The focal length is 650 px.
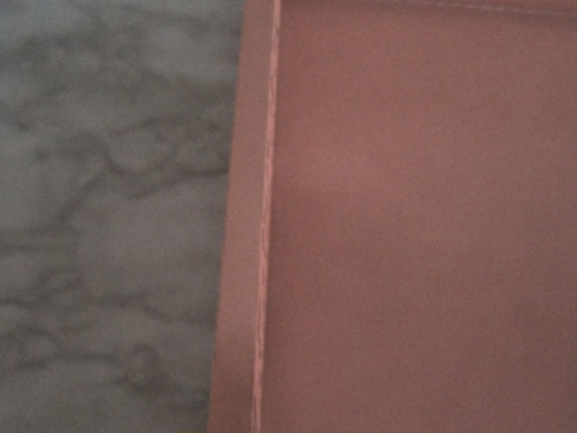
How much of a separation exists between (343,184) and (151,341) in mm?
73

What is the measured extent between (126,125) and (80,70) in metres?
0.028

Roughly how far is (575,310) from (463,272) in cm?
3.2

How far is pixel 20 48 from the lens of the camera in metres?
0.214

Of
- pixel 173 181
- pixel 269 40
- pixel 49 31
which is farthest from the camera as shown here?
pixel 49 31

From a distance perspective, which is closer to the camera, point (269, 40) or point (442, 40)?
point (269, 40)

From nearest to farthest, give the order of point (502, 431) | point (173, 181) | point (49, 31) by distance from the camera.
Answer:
point (502, 431) → point (173, 181) → point (49, 31)

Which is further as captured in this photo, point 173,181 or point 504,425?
point 173,181

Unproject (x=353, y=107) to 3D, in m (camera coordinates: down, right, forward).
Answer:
(-0.035, 0.021, 0.211)

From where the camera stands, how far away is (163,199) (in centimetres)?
19.2

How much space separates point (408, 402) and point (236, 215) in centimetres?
9.5

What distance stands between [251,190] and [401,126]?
12.2 cm

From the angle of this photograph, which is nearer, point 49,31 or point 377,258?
point 377,258

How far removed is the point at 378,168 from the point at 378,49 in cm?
4.9

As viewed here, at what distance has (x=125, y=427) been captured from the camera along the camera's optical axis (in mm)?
160

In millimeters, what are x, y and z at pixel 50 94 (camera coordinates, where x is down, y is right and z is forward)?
(-40, -77, 206)

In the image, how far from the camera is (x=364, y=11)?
0.762 ft

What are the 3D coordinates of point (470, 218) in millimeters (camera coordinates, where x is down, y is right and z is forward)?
(1, 54, 195)

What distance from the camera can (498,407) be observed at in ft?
0.553

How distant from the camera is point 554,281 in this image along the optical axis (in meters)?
0.188

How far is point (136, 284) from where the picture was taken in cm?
17.8

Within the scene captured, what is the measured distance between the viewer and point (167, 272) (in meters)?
0.181

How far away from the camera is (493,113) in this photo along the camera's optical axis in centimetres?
21.5
